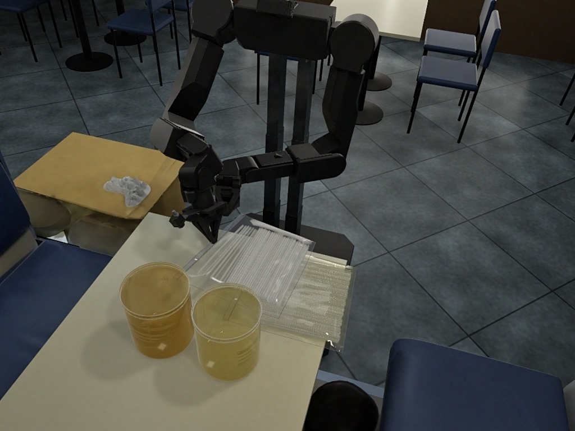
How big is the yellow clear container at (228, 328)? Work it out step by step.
Real size ≈ 20.8 cm
Opposite edges: (226, 282), (226, 381)
Size in pixels = 381 - 282 = 99 px
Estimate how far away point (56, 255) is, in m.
1.64
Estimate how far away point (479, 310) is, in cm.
230.0
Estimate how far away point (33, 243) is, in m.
1.74
